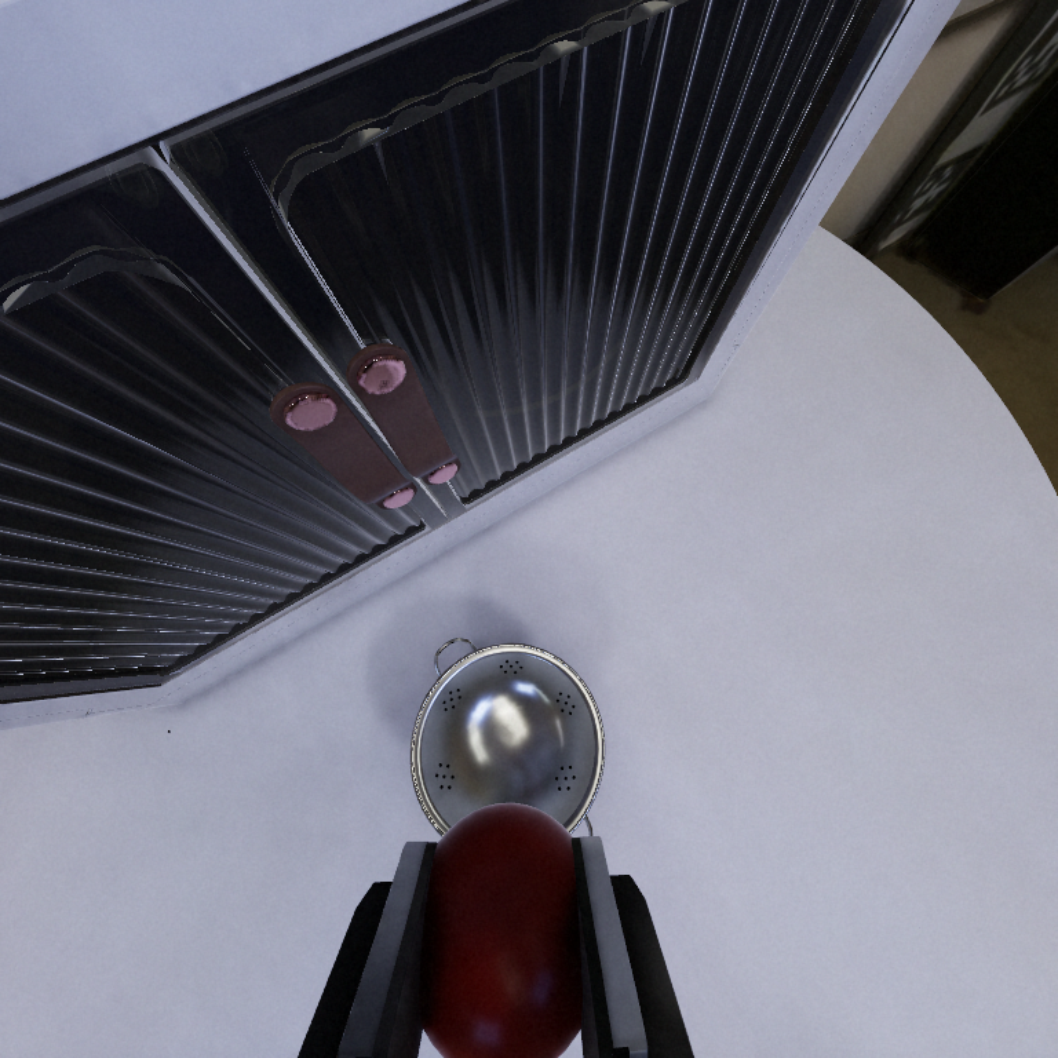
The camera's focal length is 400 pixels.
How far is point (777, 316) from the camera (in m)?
0.348
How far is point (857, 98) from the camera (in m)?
0.136
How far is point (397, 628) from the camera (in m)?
0.290
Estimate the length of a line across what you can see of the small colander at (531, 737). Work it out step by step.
Physical size ≈ 10.1 cm
Edge pixels: (412, 737), (604, 737)
Size in pixels = 604 - 412 = 192 px
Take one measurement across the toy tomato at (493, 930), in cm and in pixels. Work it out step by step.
Physical size ≈ 2.8 cm
Edge pixels: (423, 930), (579, 930)
Size in pixels = 579 - 423 = 156 px
